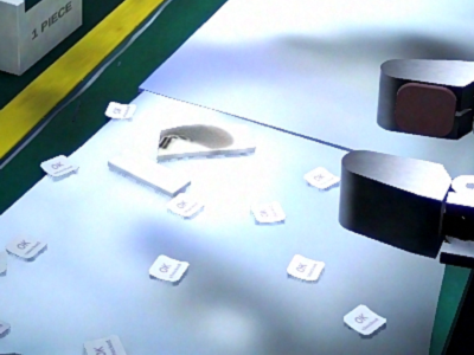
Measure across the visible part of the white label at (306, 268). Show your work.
Real size ≈ 2.1 cm
Edge pixels: (289, 263), (321, 273)
Apparent size = √((321 − 289)² + (273 − 263)²) = 34 px
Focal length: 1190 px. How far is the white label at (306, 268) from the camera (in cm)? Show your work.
Distance = focal length × real size / apparent size = 1190 × 2.1 / 34 = 73.5 cm
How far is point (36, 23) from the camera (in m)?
0.938
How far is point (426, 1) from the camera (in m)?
1.101
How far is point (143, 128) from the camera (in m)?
0.878
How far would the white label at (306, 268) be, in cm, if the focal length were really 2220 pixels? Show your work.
Distance = focal length × real size / apparent size = 2220 × 2.1 / 34 = 137.1 cm
